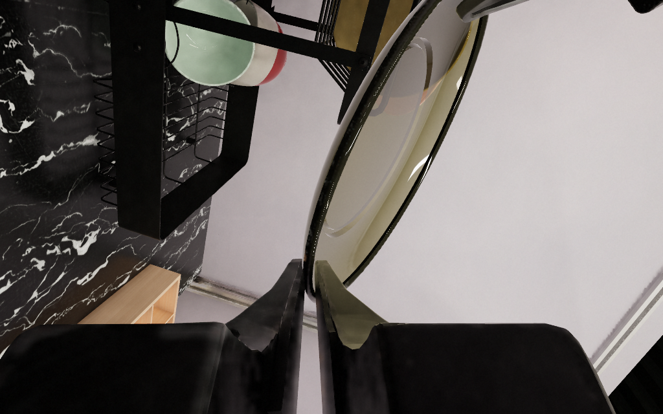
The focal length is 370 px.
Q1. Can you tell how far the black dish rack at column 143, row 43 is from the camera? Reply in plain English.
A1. Close to 31.5 centimetres.

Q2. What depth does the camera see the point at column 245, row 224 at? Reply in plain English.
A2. Roughly 83.8 centimetres.

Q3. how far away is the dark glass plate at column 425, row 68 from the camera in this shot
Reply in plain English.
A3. It's about 17.8 centimetres away.

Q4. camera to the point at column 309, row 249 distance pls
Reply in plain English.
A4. The depth is 11.7 centimetres.

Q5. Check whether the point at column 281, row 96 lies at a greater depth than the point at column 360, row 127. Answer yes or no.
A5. yes

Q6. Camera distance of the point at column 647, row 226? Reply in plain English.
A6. It's about 69.6 centimetres away.

